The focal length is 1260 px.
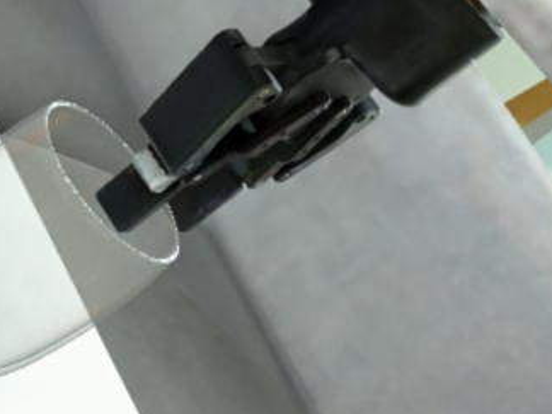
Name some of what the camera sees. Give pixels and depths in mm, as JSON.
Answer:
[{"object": "clear glass cup", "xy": [17, 217], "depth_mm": 486}]

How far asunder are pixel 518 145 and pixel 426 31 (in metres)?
0.984

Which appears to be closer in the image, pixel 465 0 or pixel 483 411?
pixel 465 0

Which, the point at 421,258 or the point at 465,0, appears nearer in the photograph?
the point at 465,0

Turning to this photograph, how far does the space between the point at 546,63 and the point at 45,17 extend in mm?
1182

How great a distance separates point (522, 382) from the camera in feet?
4.448

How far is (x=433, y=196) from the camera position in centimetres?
145.6

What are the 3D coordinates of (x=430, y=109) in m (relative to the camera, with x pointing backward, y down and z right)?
(-1.483, -0.113, 0.180)

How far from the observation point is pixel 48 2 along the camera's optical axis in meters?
1.598

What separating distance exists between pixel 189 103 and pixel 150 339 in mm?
721

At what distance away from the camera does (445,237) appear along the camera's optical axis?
143.8 centimetres

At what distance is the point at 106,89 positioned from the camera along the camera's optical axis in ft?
5.225

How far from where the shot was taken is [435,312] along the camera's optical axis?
1426mm

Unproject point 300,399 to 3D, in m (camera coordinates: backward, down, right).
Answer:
(-1.488, 0.228, 0.029)

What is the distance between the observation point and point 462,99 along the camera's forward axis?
1469 mm

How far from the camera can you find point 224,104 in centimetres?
47.4

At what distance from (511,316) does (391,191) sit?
8.38 inches
